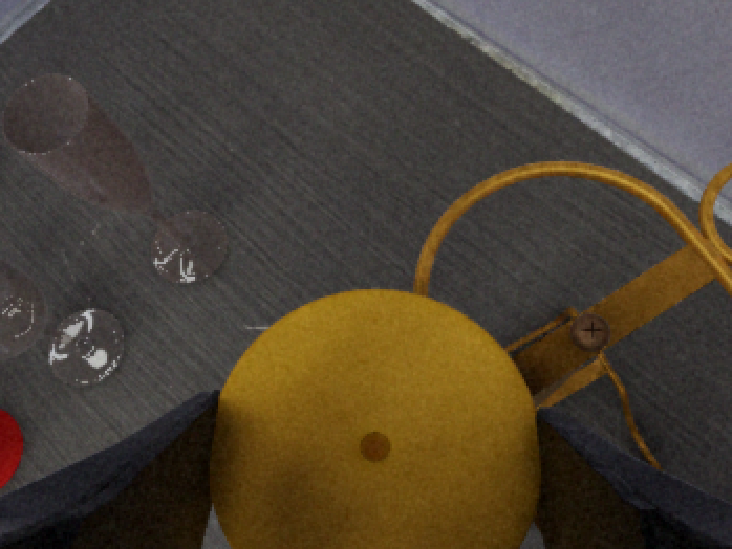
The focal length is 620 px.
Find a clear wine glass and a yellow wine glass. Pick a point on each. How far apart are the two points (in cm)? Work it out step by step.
Clear wine glass: at (93, 158), depth ≈ 36.8 cm
Yellow wine glass: at (349, 506), depth ≈ 13.8 cm
Difference in the image plane ≈ 21.1 cm
Depth difference = 36.8 − 13.8 = 23.0 cm
Straight-line distance = √(difference in the image plane² + depth difference²) = √(21.1² + 23.0²) = 31.2 cm
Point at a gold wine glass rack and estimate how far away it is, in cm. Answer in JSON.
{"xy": [594, 334], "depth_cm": 16.5}
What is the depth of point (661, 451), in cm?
46.9
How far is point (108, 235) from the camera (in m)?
0.571
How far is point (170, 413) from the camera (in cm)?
12.9
